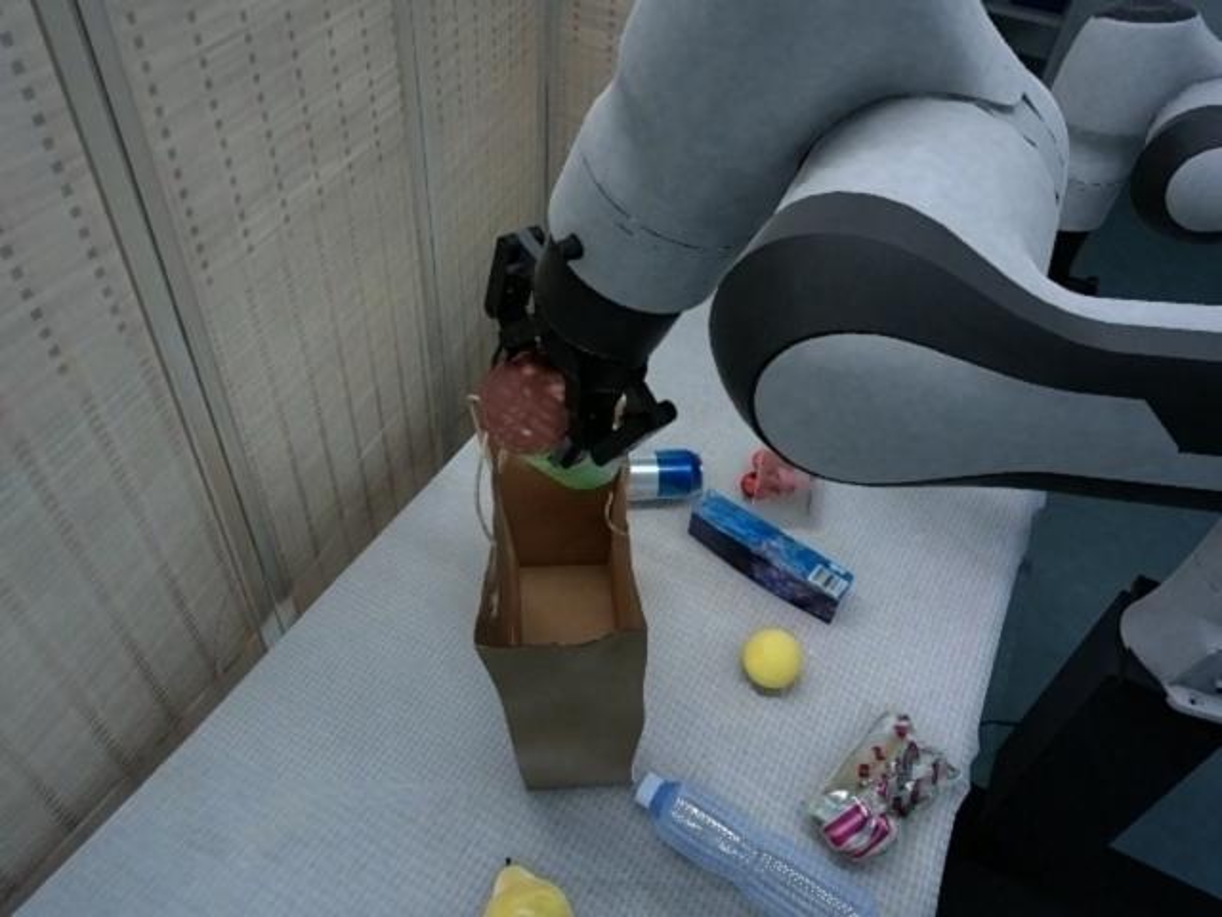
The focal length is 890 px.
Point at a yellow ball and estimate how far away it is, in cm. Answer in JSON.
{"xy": [779, 661], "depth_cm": 94.9}
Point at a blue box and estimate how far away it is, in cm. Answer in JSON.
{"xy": [808, 572], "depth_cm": 104.6}
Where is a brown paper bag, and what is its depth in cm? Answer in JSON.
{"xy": [571, 654], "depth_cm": 70.1}
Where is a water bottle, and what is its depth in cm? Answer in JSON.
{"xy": [747, 847], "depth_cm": 80.7}
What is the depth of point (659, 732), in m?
0.943
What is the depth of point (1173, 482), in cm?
26.0
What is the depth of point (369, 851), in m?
0.838
